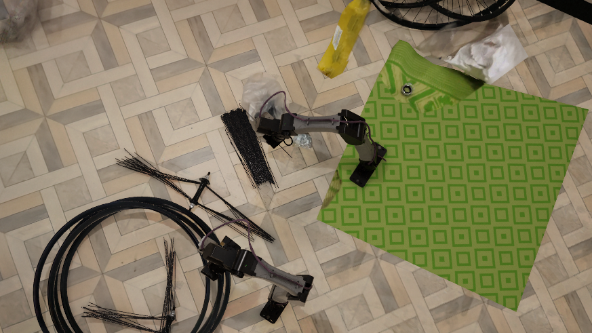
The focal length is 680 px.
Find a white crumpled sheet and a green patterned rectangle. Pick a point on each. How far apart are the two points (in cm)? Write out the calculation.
White crumpled sheet: pixel (506, 50), depth ≈ 306.0 cm
Green patterned rectangle: pixel (431, 187), depth ≈ 285.2 cm
Offset across the image ≈ 72.3 cm
Depth offset = 306.0 − 285.2 = 20.8 cm
Total distance = √(offset across the image² + depth offset²) = √(72.3² + 20.8²) = 75.2 cm
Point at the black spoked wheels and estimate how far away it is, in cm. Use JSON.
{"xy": [479, 17], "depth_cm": 291.3}
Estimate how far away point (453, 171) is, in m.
2.882
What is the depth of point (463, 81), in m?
2.995
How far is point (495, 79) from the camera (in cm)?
302.4
